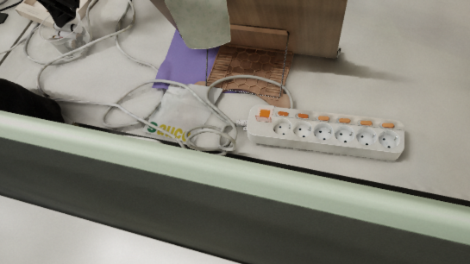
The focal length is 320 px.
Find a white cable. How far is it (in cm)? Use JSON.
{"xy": [54, 62], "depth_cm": 87.8}
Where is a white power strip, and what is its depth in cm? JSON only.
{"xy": [384, 135], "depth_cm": 64.1}
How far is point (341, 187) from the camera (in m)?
0.22
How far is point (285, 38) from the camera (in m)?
0.71
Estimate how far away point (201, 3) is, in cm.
58.6
